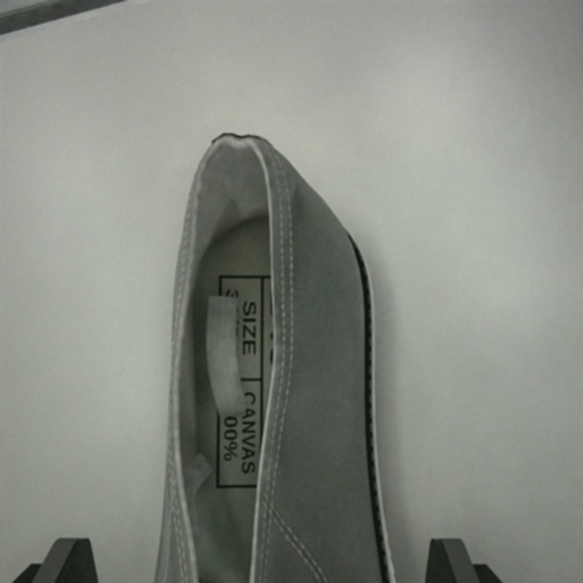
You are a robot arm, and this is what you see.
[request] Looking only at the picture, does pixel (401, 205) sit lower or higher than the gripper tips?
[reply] higher
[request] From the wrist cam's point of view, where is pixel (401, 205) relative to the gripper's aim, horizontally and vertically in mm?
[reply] 50 right, 74 up
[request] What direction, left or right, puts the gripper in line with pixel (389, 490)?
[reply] right
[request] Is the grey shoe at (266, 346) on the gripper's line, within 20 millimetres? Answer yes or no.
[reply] no
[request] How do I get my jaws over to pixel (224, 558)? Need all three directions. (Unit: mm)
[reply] 14 left, 25 down, 16 forward
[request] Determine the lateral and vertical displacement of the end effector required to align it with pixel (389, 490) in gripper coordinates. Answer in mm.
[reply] 43 right, 19 down
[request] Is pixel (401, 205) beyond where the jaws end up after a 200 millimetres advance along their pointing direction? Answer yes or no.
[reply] no
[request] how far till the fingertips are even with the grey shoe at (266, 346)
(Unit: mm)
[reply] 46
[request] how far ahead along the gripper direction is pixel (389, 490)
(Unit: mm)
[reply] 39
